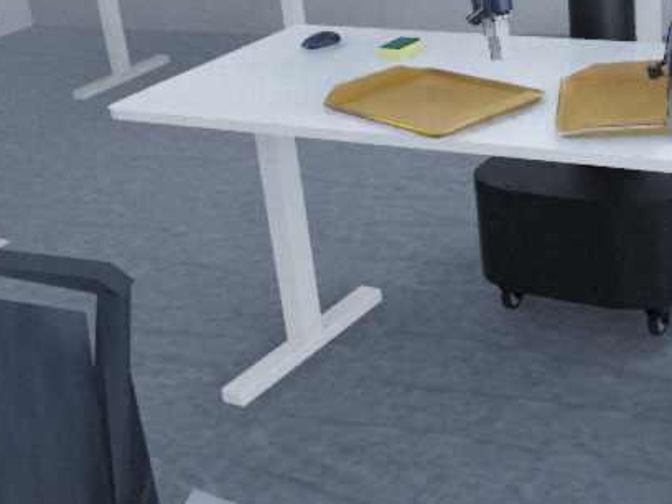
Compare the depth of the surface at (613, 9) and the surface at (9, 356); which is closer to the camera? the surface at (9, 356)
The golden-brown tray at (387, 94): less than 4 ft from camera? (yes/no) no
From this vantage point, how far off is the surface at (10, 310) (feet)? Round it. 5 ft
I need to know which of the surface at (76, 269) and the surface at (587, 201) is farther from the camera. the surface at (587, 201)
